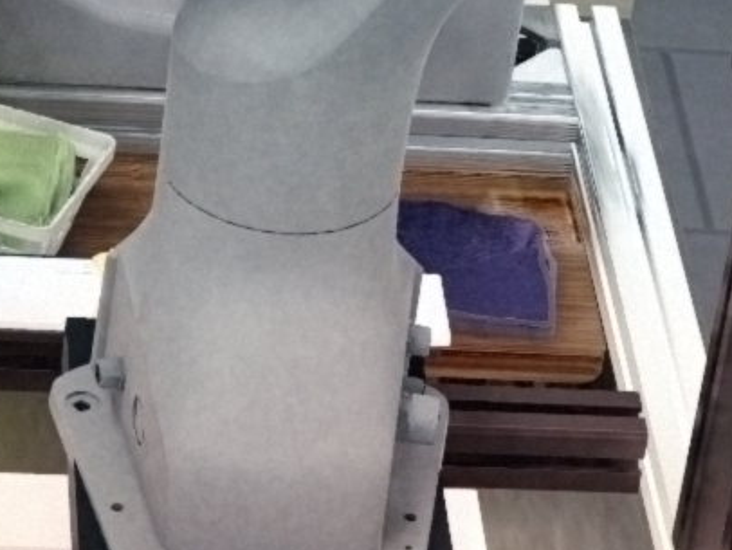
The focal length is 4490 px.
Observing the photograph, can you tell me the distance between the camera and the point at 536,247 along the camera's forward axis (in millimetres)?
2464

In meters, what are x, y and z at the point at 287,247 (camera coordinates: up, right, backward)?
(0.012, -0.035, -1.997)

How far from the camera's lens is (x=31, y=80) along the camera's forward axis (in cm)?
248.4

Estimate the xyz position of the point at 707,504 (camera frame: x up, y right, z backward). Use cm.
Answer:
(-11.1, 16.5, -216.4)

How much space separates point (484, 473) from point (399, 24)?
16.46 inches

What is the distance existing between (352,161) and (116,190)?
51.6 cm

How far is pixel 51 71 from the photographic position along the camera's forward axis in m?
2.482

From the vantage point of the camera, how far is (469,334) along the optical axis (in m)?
2.406

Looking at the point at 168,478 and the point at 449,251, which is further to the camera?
the point at 449,251

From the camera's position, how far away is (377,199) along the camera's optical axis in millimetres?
2007

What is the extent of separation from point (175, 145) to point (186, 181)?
0.017 meters

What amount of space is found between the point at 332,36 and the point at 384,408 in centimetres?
18.1

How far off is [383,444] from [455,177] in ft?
1.782

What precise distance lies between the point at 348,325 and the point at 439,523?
109 mm

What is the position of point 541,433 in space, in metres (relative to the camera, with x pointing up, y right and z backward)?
(-0.081, 0.089, -2.282)

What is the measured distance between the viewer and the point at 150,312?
6.644ft

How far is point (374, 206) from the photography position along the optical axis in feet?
6.586

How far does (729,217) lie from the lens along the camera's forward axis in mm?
4096

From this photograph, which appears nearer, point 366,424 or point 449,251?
point 366,424

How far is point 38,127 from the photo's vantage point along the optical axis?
2416 millimetres
